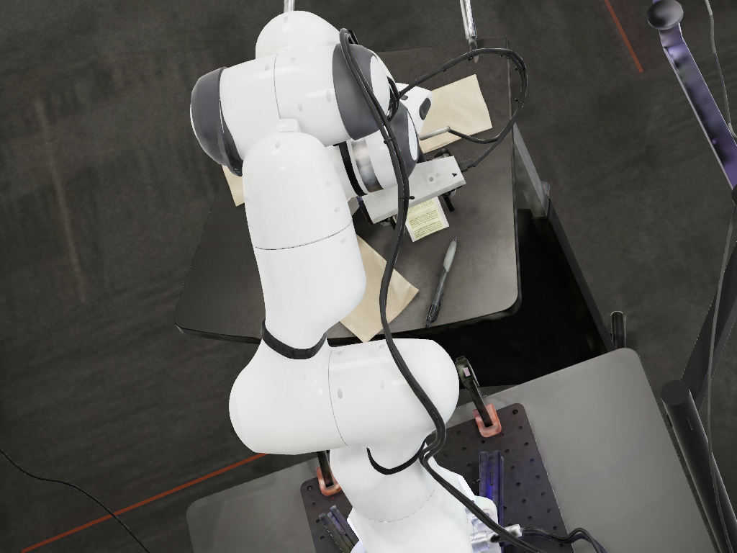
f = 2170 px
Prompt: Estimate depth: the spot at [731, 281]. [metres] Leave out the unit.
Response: 2.16

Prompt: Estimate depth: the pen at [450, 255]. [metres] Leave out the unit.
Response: 2.95

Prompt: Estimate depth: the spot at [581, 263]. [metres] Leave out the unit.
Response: 4.10

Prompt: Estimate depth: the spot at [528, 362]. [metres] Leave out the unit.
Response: 3.81

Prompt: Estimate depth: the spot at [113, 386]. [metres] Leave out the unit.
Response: 4.26

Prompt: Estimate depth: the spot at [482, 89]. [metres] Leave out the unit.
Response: 3.11

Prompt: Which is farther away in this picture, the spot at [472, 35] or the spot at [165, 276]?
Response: spot at [165, 276]

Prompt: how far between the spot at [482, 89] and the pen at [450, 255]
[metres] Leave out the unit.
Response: 0.29

